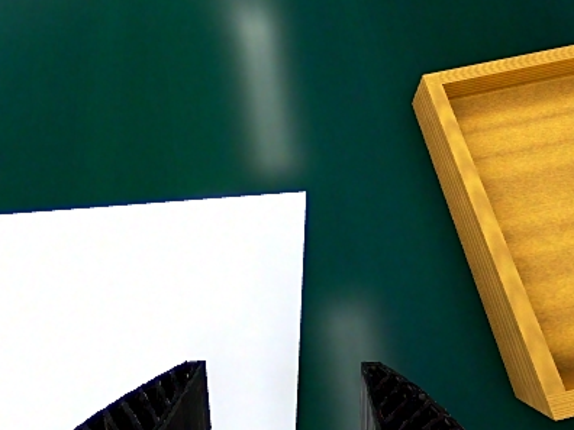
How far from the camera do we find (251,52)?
0.648ft

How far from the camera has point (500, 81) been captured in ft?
0.467

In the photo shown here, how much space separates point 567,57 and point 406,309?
16.0 centimetres

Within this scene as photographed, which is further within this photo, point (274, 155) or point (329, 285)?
point (274, 155)

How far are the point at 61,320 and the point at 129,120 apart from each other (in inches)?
4.66

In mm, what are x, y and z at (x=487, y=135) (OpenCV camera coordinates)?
(115, -45, 145)

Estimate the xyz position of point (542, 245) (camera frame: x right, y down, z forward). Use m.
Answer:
(0.128, 0.014, 0.127)

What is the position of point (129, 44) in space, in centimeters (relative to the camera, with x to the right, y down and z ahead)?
(-10.7, -12.4, 21.8)

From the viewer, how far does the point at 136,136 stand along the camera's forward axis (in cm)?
19.6

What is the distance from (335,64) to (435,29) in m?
0.074

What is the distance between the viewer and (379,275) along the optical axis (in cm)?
14.7

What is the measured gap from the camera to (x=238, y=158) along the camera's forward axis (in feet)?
0.587

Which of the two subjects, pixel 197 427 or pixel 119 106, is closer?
pixel 197 427

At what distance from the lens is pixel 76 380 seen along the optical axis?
0.531 feet

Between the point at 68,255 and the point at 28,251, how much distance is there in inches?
0.95

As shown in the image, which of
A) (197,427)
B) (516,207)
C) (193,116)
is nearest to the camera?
(197,427)

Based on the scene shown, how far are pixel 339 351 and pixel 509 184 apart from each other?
12.2 cm

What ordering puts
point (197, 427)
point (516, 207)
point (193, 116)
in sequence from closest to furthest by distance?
point (197, 427) < point (516, 207) < point (193, 116)

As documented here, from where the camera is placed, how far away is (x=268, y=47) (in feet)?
0.644

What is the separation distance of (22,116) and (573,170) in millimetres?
335

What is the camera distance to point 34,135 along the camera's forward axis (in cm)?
21.0

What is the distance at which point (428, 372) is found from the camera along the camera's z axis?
13.3 centimetres
